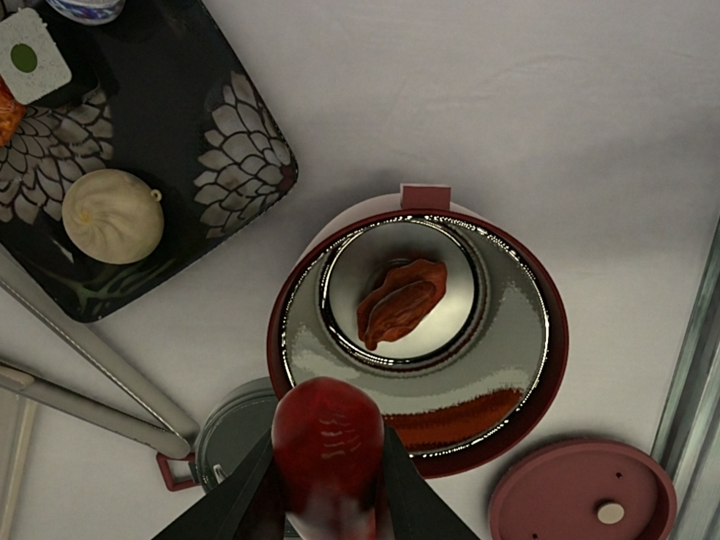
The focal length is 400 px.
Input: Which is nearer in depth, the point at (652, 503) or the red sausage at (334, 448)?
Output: The red sausage at (334, 448) is nearer the lens.
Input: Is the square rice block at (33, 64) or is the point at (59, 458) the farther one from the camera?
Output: Looks like the point at (59, 458).
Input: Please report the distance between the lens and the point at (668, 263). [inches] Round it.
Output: That's 11 inches.
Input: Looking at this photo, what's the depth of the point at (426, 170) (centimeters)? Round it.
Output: About 26 centimeters.
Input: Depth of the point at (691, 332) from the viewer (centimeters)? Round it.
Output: Depth: 30 centimeters.
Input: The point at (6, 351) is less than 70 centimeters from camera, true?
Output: Yes
